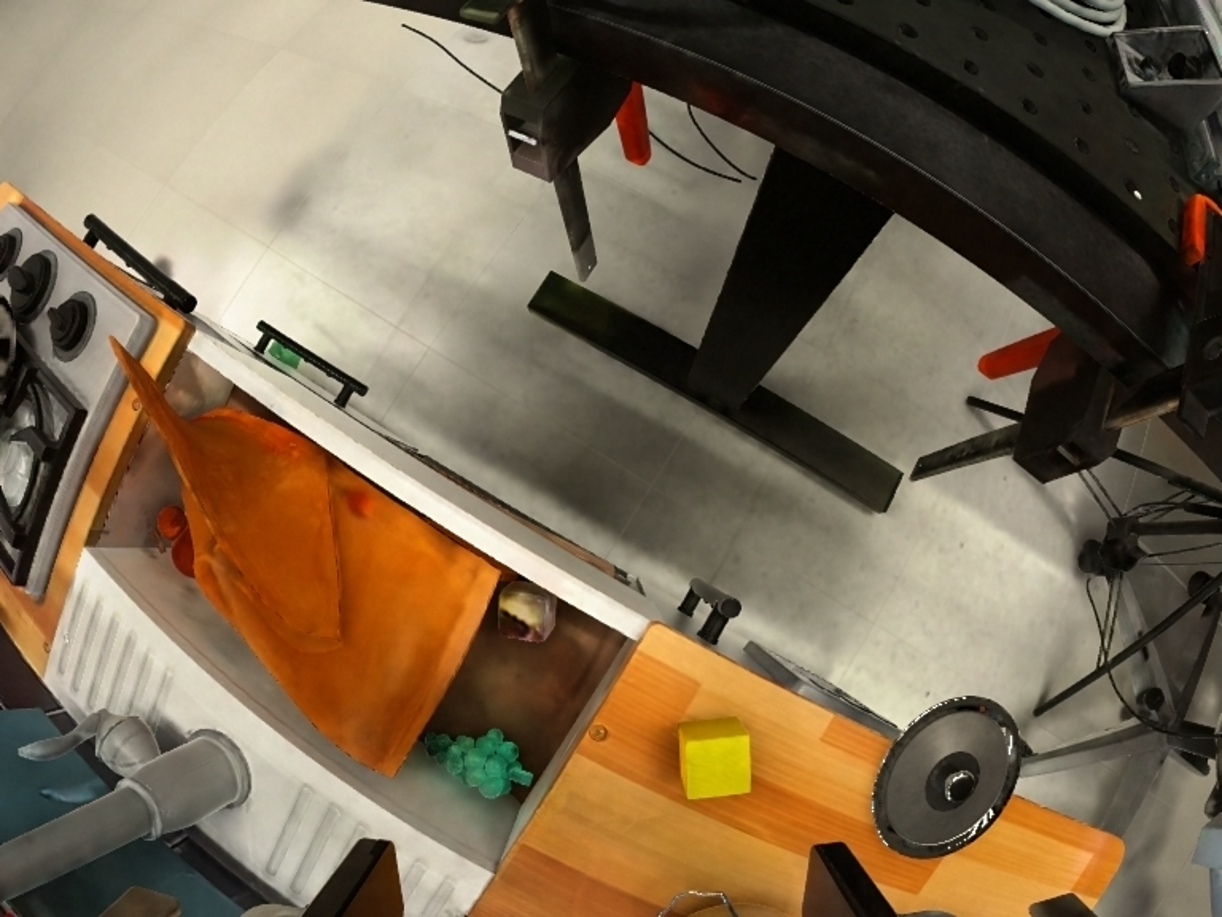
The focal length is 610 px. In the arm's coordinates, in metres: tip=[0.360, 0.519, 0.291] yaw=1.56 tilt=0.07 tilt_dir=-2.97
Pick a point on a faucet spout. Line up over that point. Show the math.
Faucet spout: at (53, 849)
Where the gripper would land: (612, 657)
Gap right in the image ≈ -0.219 m
Gap up in the image ≈ -0.065 m
Image right, in the arm's axes = (cos(yaw), sin(yaw)) = (cos(1.56), sin(1.56)) = (0.011, 1.000)
Image up, in the arm's axes = (-sin(yaw), cos(yaw)) = (-1.000, 0.011)
Move = gap right · image right + gap up · image up = -0.219 · (0.011, 1.000) + (-0.065) · (-1.000, 0.011) = (0.063, -0.220) m
Goal = tip + move = (0.360, 0.519) + (0.063, -0.220) = (0.423, 0.299) m
Distance to move = √(0.063² + (-0.220)²) = 0.229 m
Already lined up (within 0.02 m)? 0.229 ≥ 0.02, so no
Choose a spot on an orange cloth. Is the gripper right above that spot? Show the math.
Orange cloth: at (320, 540)
Where the gripper would land: (612, 657)
Gap right in the image ≈ -0.160 m
Gap up in the image ≈ 0.067 m
Image right, in the arm's axes = (cos(yaw), sin(yaw)) = (cos(1.56), sin(1.56)) = (0.011, 1.000)
Image up, in the arm's axes = (-sin(yaw), cos(yaw)) = (-1.000, 0.011)
Move = gap right · image right + gap up · image up = -0.160 · (0.011, 1.000) + 0.067 · (-1.000, 0.011) = (-0.069, -0.159) m
Goal = tip + move = (0.360, 0.519) + (-0.069, -0.159) = (0.291, 0.360) m
Distance to move = √((-0.069)² + (-0.159)²) = 0.173 m
Lined up (within 0.02 m)? 0.173 ≥ 0.02, so no
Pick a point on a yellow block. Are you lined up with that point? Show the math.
Yellow block: at (713, 744)
Where the gripper would land: (612, 657)
Gap right in the image ≈ 0.045 m
Gap up in the image ≈ -0.019 m
Image right, in the arm's axes = (cos(yaw), sin(yaw)) = (cos(1.56), sin(1.56)) = (0.011, 1.000)
Image up, in the arm's axes = (-sin(yaw), cos(yaw)) = (-1.000, 0.011)
Move = gap right · image right + gap up · image up = 0.045 · (0.011, 1.000) + (-0.019) · (-1.000, 0.011) = (0.019, 0.045) m
Goal = tip + move = (0.360, 0.519) + (0.019, 0.045) = (0.379, 0.564) m
Distance to move = √(0.019² + 0.045²) = 0.049 m
Lined up (within 0.02 m)? 0.049 ≥ 0.02, so no
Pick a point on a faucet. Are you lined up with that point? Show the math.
Faucet: at (201, 784)
Where the gripper would land: (612, 657)
Gap right in the image ≈ -0.209 m
Gap up in the image ≈ -0.063 m
Image right, in the arm's axes = (cos(yaw), sin(yaw)) = (cos(1.56), sin(1.56)) = (0.011, 1.000)
Image up, in the arm's axes = (-sin(yaw), cos(yaw)) = (-1.000, 0.011)
Move = gap right · image right + gap up · image up = -0.209 · (0.011, 1.000) + (-0.063) · (-1.000, 0.011) = (0.061, -0.210) m
Goal = tip + move = (0.360, 0.519) + (0.061, -0.210) = (0.421, 0.309) m
Distance to move = √(0.061² + (-0.210)²) = 0.219 m
Lined up (within 0.02 m)? 0.219 ≥ 0.02, so no
